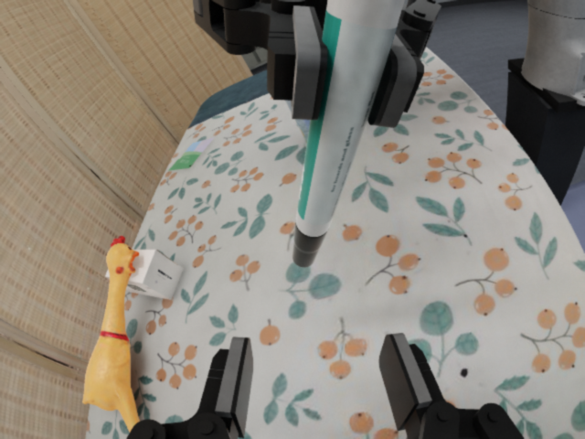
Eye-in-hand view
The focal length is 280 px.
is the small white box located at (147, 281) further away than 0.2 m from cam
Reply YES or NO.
YES

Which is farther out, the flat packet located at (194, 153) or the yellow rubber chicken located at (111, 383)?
The flat packet

